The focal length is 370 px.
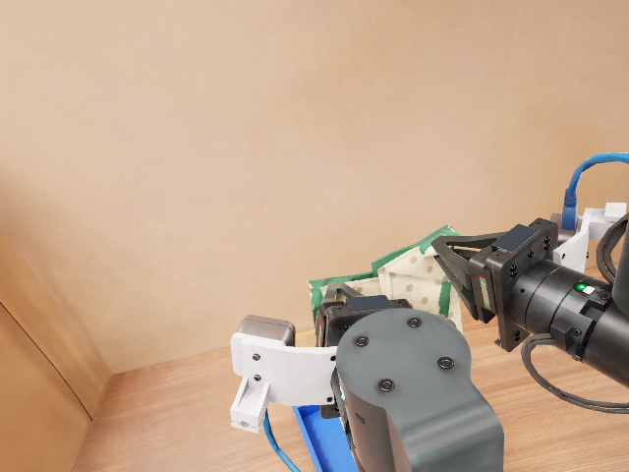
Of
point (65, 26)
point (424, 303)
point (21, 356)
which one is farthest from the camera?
point (21, 356)

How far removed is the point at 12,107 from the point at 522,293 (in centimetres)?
65.2

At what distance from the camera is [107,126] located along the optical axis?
53.5 cm

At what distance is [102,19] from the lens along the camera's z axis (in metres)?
0.466

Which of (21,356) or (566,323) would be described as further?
(21,356)

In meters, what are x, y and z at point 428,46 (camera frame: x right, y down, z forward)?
(0.169, -0.280, 0.540)

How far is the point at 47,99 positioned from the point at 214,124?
0.223 meters

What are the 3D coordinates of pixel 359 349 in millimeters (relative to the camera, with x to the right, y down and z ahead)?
(20, 50, 162)

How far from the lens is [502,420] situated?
606 mm

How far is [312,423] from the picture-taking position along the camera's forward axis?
0.644 m

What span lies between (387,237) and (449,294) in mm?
326

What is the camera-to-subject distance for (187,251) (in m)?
0.669

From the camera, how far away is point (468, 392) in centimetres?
13.5

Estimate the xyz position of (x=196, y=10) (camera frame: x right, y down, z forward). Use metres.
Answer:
(-0.154, -0.294, 0.476)

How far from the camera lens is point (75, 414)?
0.675 metres

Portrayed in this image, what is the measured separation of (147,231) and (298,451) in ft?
1.487

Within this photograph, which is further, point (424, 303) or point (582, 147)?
point (582, 147)

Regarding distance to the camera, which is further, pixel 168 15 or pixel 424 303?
pixel 168 15

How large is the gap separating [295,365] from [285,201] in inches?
16.63

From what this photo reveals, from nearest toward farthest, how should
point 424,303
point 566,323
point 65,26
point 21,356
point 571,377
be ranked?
point 566,323, point 424,303, point 65,26, point 21,356, point 571,377

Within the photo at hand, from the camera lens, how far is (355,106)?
57.3 cm

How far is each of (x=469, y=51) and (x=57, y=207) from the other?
2.258ft

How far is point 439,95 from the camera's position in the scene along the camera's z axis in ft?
1.909
